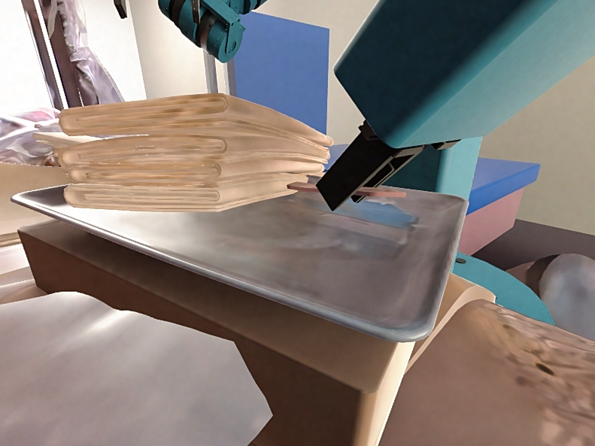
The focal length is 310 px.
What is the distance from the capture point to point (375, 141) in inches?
7.18

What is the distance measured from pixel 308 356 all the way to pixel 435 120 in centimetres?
11.5

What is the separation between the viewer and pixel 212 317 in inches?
6.53

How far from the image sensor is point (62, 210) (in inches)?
10.47

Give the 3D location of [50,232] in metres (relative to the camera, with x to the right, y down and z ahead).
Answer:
(-0.209, 0.009, 0.266)

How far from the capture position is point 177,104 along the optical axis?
0.616ft

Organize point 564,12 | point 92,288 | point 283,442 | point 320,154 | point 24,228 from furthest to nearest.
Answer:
1. point 320,154
2. point 24,228
3. point 92,288
4. point 283,442
5. point 564,12

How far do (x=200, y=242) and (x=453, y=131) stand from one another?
16.9 centimetres

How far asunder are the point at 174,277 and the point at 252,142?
108 mm

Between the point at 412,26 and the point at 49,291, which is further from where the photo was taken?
the point at 49,291

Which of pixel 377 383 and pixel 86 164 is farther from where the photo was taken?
pixel 86 164

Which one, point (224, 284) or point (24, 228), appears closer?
point (224, 284)

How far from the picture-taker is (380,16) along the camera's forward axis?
0.116 m

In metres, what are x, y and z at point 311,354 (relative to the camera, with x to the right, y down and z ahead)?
(0.006, 0.062, 0.142)

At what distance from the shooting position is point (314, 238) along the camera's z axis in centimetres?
23.2

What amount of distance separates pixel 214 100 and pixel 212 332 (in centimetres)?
12.8

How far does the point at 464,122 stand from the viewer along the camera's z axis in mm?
153

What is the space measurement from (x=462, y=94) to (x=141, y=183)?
192mm

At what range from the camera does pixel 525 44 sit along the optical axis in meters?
0.105

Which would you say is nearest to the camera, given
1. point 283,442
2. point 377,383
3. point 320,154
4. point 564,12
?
point 564,12

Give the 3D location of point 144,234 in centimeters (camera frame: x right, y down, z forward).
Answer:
(-11.1, 0.9, 22.8)

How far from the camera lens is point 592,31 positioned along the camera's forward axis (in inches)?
5.19

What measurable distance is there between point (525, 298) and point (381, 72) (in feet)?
2.482
